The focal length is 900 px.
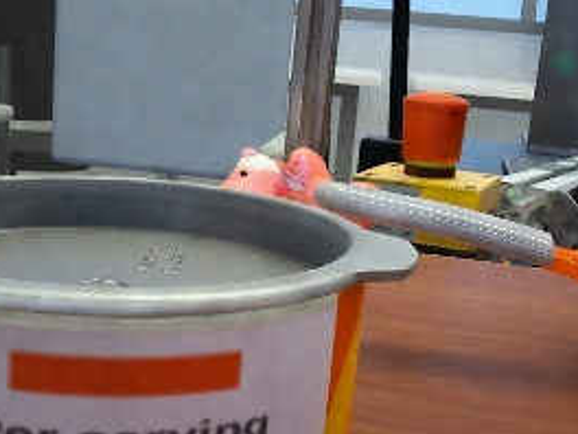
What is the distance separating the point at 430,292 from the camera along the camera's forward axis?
0.30 metres

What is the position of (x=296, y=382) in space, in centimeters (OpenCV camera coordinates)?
(0.1, 1.7, 9.1)

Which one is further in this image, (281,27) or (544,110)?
(281,27)

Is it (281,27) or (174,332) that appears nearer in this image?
(174,332)

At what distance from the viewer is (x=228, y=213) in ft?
0.45

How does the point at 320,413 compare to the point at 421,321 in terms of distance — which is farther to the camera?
the point at 421,321

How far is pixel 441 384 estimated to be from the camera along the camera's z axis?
0.22 meters

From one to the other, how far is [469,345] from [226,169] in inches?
54.85

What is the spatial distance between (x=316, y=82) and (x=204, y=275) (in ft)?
1.59

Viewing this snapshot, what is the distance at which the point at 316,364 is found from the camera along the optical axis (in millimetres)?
93

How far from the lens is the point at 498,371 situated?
23.5cm

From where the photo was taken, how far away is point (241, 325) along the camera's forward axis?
85 mm

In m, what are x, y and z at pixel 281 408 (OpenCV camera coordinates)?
(-0.001, 0.019, 0.090)

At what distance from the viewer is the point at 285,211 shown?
13.0 cm

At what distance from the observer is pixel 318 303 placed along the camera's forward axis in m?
0.09

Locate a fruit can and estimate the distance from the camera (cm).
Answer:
(206,231), 13.9 cm

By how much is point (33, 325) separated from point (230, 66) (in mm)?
1543
